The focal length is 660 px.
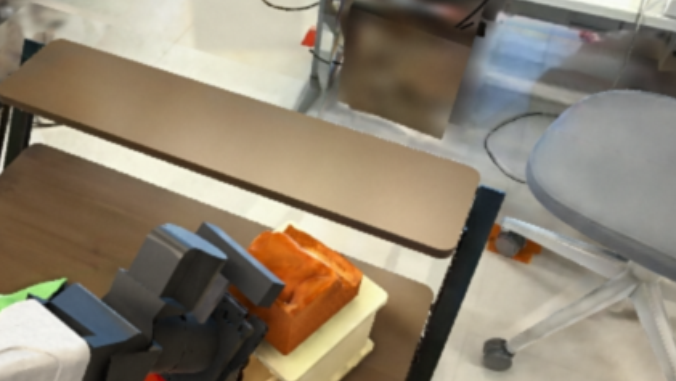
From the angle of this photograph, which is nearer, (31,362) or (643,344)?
(31,362)

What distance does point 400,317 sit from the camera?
32.28 inches

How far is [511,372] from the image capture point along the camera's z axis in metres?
1.606

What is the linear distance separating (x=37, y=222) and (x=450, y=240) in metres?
0.539

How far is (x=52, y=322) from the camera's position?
0.397 m

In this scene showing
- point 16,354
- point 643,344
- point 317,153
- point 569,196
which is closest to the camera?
point 16,354

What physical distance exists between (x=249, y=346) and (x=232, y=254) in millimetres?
95

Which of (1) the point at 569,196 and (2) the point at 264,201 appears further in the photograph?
(2) the point at 264,201

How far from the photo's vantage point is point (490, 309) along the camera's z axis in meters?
1.722

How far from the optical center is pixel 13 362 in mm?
350

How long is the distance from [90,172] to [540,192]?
877 mm

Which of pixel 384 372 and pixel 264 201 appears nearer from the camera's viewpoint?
pixel 384 372

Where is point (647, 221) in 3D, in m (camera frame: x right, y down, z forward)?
(0.561, 0.059, 1.309)

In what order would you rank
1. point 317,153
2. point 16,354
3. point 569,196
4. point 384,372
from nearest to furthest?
point 16,354 → point 384,372 → point 317,153 → point 569,196

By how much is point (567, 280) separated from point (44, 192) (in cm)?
139.6

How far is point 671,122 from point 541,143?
0.291 m

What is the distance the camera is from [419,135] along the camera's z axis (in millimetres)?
2148

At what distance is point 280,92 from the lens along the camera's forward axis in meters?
2.218

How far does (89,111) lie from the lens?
82.4 centimetres

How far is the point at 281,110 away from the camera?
87.0 centimetres

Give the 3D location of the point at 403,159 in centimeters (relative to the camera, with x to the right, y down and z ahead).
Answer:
(7.7, -3.7, 83.0)

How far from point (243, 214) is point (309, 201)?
1096 mm

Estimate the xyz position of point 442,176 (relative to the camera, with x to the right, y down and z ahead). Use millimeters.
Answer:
(121, -16, 817)
